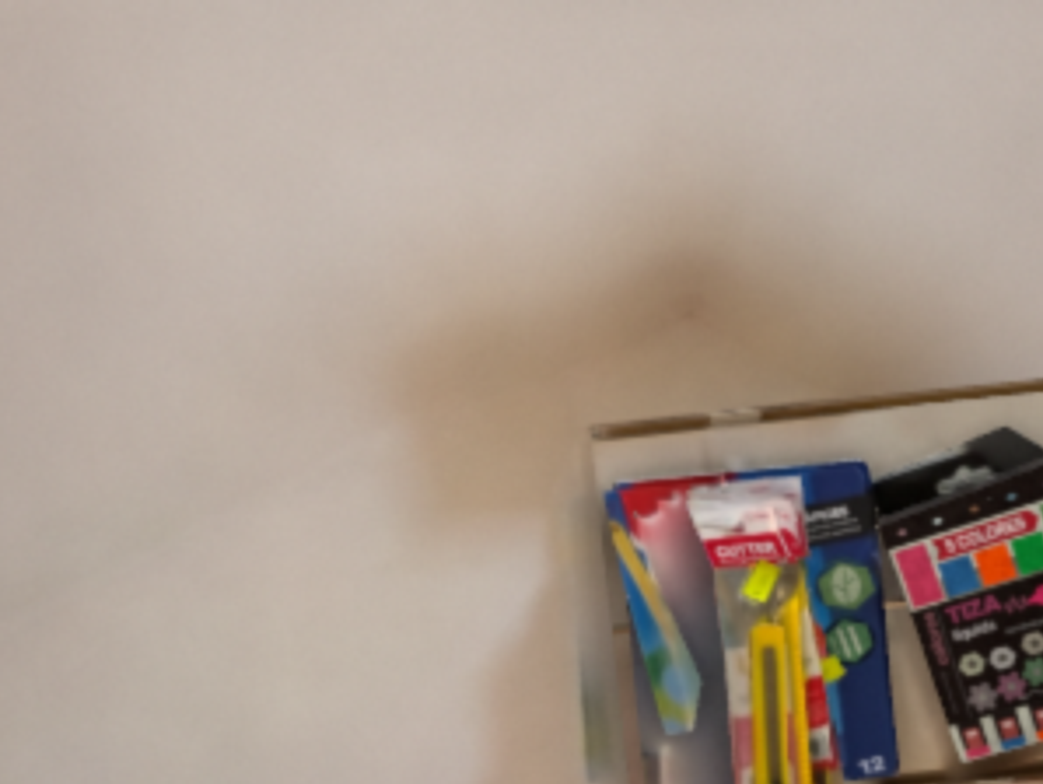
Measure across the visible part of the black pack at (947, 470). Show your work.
Actual span ≈ 8.6 cm
Edges: (872, 496), (1033, 441)
Span in pixels = √((1033 - 872)² + (496 - 441)²) = 170 px
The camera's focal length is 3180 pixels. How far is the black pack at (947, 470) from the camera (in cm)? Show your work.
Depth = focal length · actual span / span in pixels = 3180 · 8.6 / 170 = 160.9 cm
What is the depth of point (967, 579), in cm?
161.0
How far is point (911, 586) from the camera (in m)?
1.61
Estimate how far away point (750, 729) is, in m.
1.58
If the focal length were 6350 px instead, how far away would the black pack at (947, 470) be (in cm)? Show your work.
Depth = focal length · actual span / span in pixels = 6350 · 8.6 / 170 = 321.2 cm
